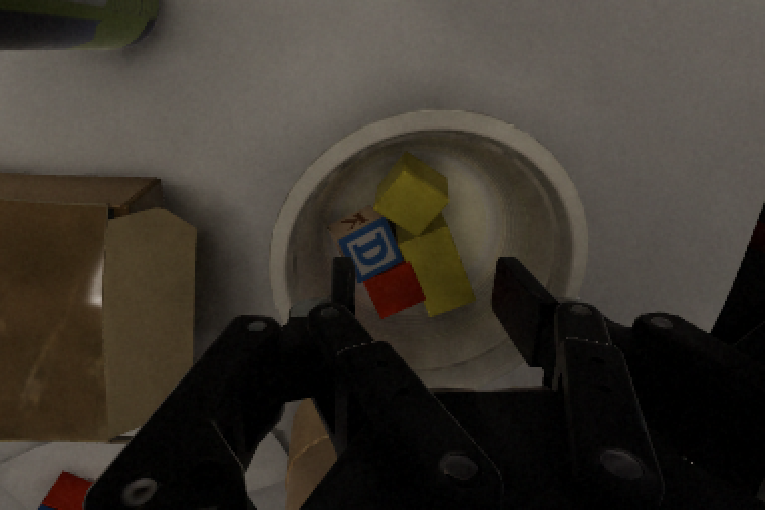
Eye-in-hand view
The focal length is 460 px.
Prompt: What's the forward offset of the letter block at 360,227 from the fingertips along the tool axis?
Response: ~2.9 in

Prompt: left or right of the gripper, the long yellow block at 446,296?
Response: Right

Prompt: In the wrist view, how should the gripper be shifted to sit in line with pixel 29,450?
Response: Left: 10.3 in; down: 7.7 in

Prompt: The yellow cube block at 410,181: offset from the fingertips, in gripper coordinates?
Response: Right: 0.2 in; up: 0.7 in; forward: 2.6 in

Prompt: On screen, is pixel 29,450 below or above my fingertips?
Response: Below

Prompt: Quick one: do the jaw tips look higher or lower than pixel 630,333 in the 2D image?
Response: Higher

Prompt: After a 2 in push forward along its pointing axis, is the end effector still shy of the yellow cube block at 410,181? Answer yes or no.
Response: Yes

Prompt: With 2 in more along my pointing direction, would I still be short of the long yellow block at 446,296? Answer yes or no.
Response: Yes

